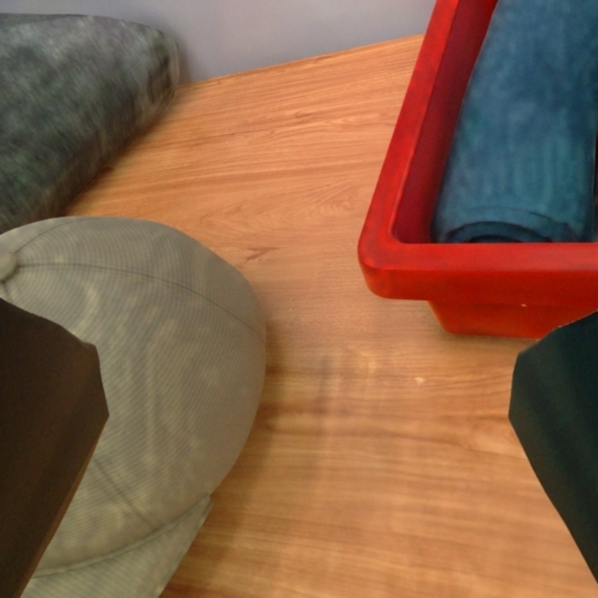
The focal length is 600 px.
depth from camera for the surface at <244, 89>
In cm, please. 54.2
Camera-to-surface at <369, 110> range? In cm, please. 45.4
what is the distance from camera to the surface at <272, 303> minus the distance to the surface at <589, 114>
In cm, please. 7.1
Of the two, the surface at <545, 388> and the surface at <272, 223>, which is closest to the camera? surface at <545, 388>
Work out how far the surface at <33, 454> is from the camera's viewpoint. In cm, please. 6.5
